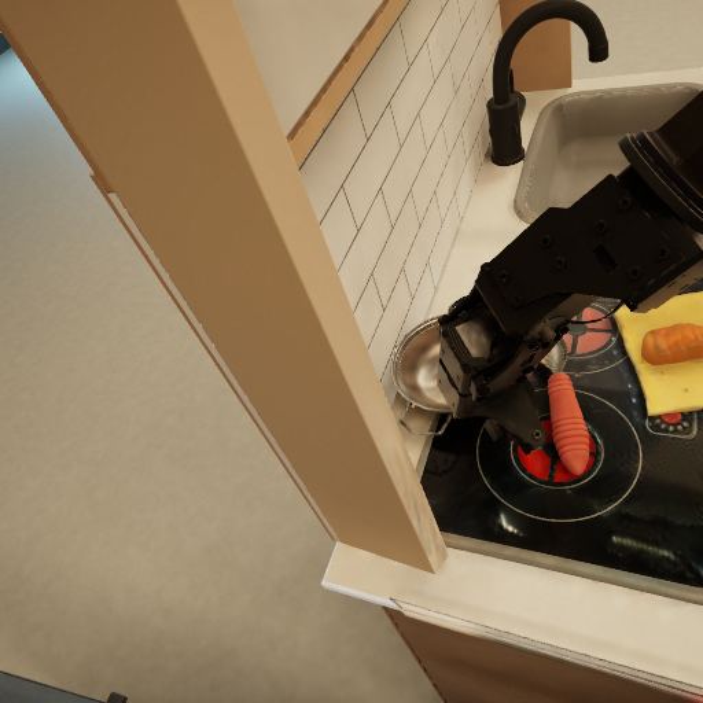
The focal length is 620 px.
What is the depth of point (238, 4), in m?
0.182
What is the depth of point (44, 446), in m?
1.590
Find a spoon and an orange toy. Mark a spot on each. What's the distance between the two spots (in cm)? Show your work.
Spoon: pixel (571, 426), depth: about 41.9 cm
Orange toy: pixel (676, 346), depth: about 43.4 cm
Offset in the image plane: about 9.5 cm
Depth offset = 43.4 - 41.9 = 1.5 cm
Total distance = sqrt(offset in the image plane^2 + depth offset^2) = sqrt(9.5^2 + 1.5^2) = 9.6 cm
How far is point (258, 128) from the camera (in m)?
0.180
